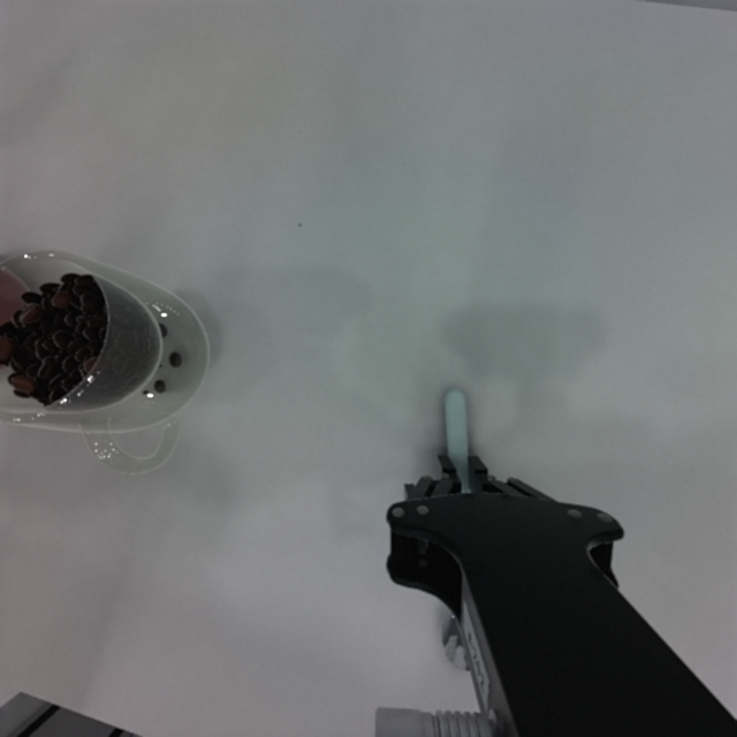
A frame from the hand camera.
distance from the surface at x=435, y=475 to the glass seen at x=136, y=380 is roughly 18 cm
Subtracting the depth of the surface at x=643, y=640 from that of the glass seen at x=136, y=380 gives 8 cm.
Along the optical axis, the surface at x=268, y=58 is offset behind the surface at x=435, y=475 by 6 cm.
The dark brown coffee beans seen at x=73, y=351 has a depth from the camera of 15 cm.
